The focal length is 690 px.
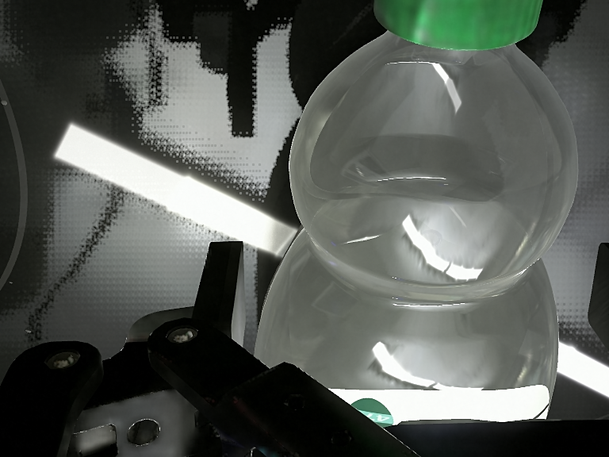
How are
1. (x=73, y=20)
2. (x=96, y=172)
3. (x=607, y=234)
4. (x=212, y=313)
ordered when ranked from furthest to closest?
(x=607, y=234) → (x=96, y=172) → (x=73, y=20) → (x=212, y=313)

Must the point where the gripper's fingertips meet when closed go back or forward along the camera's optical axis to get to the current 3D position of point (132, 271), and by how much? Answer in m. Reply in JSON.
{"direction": "forward", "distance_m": 0.035}

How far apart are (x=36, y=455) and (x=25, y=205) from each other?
115 mm

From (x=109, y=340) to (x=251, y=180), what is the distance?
83 millimetres

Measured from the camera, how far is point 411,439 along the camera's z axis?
9.6cm

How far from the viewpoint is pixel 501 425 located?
9.9 centimetres

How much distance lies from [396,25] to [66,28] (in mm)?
80

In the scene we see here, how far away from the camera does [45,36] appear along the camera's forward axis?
0.521 ft

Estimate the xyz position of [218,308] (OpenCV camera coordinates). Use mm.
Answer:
(-16, 15, 129)

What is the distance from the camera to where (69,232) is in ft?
0.649

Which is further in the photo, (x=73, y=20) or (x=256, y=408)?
(x=73, y=20)

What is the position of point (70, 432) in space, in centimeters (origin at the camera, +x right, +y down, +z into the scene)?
(-3.4, 2.9, 9.9)

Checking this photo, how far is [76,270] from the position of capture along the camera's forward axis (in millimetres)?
208

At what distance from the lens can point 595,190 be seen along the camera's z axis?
193 millimetres

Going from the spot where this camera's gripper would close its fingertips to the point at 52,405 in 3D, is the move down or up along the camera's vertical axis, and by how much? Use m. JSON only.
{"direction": "down", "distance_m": 0.018}

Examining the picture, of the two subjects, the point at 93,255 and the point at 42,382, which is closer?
the point at 42,382

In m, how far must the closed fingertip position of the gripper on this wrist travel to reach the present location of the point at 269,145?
0.047

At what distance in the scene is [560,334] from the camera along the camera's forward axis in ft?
0.768

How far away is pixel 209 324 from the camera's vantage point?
119 mm

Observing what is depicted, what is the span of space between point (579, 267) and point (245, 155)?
0.359ft

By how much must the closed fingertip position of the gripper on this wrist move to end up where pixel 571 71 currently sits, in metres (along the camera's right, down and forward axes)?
(0.038, -0.045, -0.005)

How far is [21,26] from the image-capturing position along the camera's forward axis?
15.7 cm

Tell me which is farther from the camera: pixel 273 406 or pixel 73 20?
pixel 73 20

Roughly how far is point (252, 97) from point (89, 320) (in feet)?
0.324

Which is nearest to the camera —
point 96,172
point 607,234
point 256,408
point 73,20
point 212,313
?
point 256,408

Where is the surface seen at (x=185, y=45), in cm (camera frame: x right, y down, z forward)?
(-2.8, -4.3, 16.1)

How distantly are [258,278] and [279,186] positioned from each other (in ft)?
0.120
